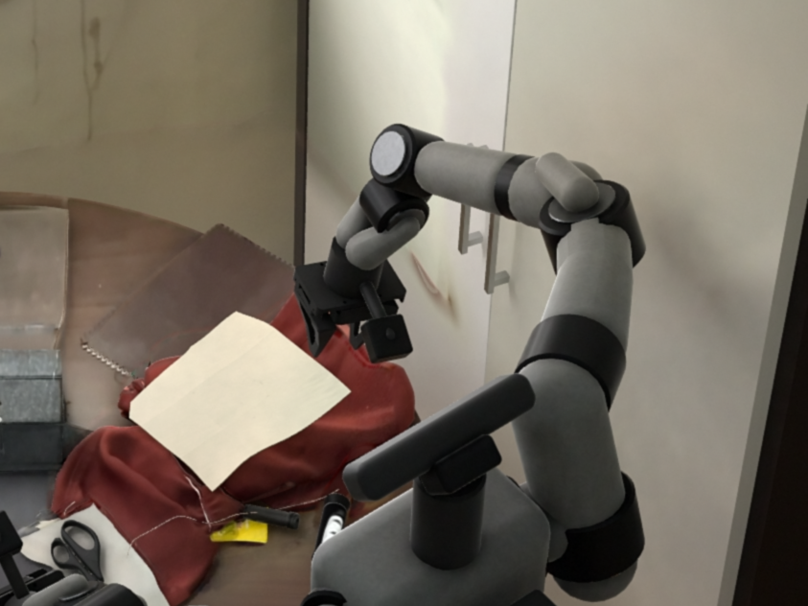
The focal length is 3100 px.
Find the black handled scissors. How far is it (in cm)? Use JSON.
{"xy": [94, 553], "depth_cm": 318.5}
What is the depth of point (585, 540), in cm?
268.1
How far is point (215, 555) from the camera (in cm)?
321.4
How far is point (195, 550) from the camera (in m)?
3.204
